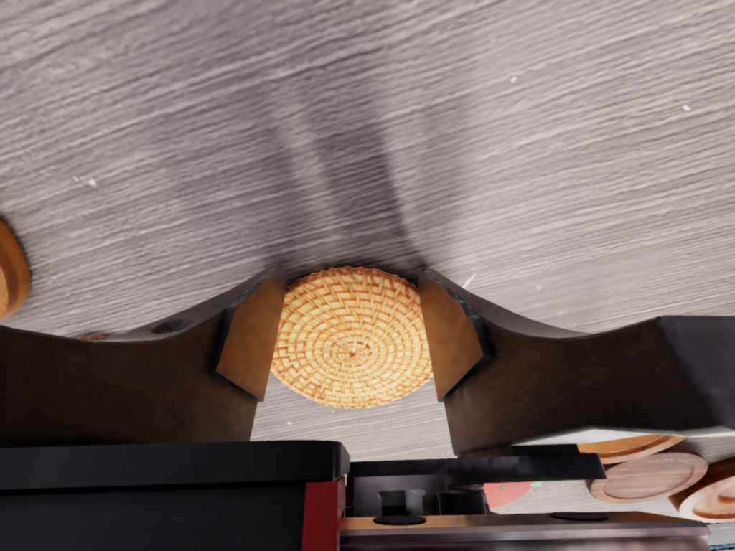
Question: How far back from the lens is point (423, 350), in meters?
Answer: 0.172

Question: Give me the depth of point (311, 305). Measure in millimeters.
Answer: 155

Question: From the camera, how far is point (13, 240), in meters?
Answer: 0.139

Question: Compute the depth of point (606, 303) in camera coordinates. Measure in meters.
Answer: 0.164

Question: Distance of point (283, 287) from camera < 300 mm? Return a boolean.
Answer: True

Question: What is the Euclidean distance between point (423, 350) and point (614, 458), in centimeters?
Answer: 18.9

